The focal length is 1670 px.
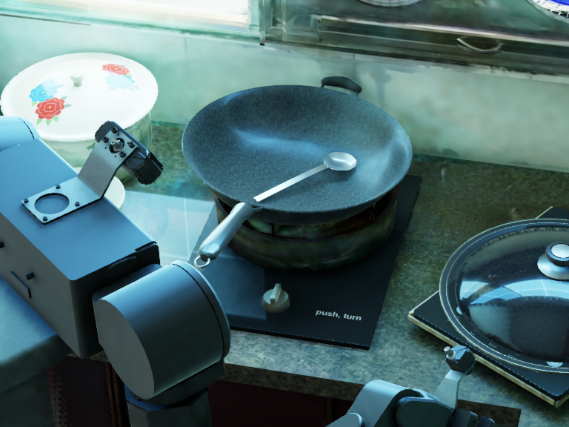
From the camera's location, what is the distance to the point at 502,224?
2.697m

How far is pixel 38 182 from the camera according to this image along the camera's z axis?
1.950 meters

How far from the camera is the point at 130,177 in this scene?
2867mm

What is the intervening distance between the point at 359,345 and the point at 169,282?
773 millimetres

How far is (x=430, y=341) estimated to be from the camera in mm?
2538

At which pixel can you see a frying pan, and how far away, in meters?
(254, 149), 2.783 meters

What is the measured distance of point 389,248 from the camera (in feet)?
8.862

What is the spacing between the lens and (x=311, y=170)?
8.954ft

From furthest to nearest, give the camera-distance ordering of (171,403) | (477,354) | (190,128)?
(190,128) > (477,354) > (171,403)

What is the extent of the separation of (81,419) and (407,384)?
57.4 centimetres

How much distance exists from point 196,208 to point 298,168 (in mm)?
188

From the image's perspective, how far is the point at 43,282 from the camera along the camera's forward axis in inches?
74.18

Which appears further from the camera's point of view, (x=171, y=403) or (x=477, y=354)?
(x=477, y=354)

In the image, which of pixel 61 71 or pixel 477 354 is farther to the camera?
pixel 61 71

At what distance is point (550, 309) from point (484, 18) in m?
0.551

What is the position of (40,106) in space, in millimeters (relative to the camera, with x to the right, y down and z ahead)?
(-408, -179, 2794)

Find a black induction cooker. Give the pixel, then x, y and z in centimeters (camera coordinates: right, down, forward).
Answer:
[446, 332], at (24.2, 17.8, 249.9)

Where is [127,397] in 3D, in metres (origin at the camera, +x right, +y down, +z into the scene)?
(-0.175, 0.205, 1.860)

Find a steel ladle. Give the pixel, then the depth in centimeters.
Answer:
(346, 164), 276.2 centimeters

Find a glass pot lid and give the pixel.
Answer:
[521,316]

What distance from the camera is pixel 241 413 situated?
2612mm
